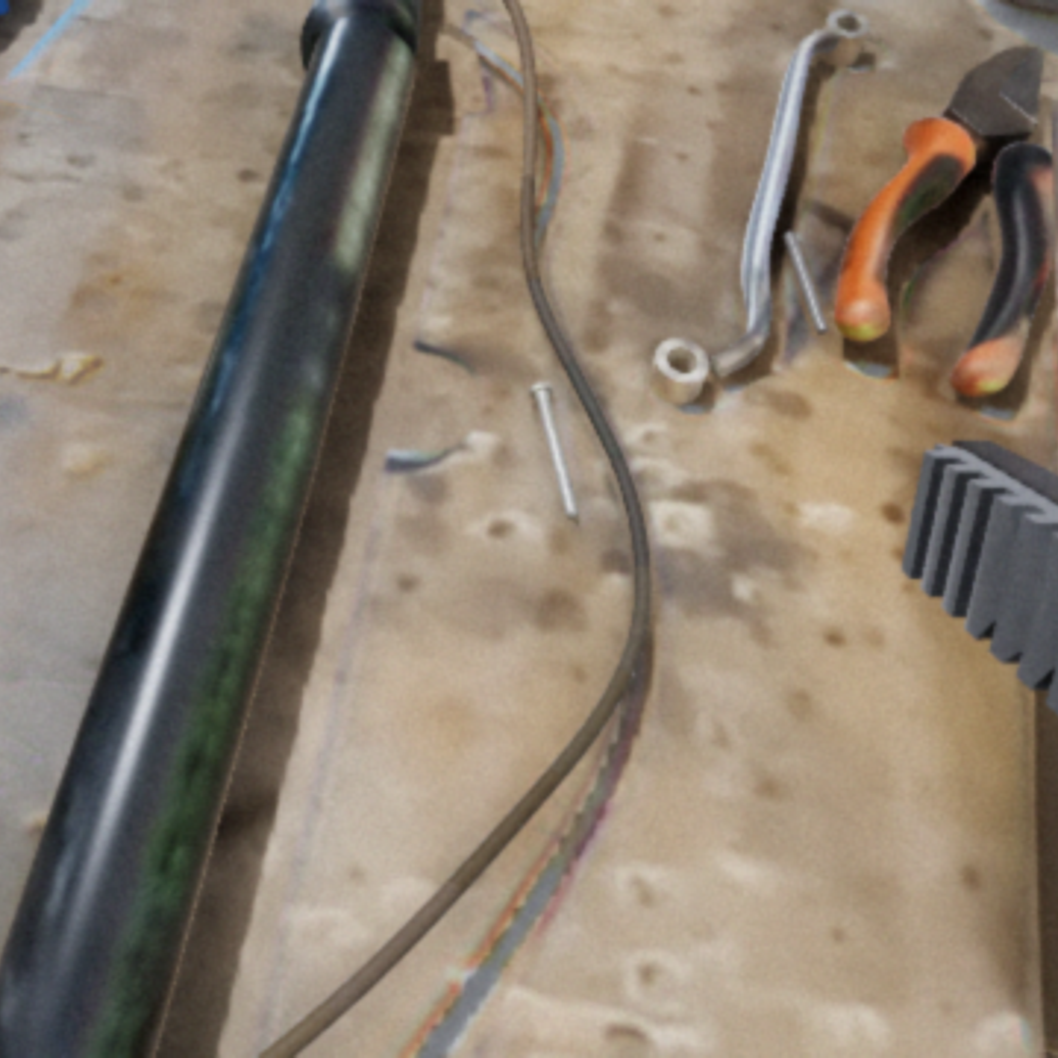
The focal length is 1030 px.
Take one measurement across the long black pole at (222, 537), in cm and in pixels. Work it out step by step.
Real size ≈ 3.5 cm
Endpoints: (153, 515), (290, 560)
Apparent size = sqrt((290 - 153)^2 + (560 - 515)^2) = 144 px
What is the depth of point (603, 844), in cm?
24.4
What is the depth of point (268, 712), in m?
0.257
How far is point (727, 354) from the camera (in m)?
0.305
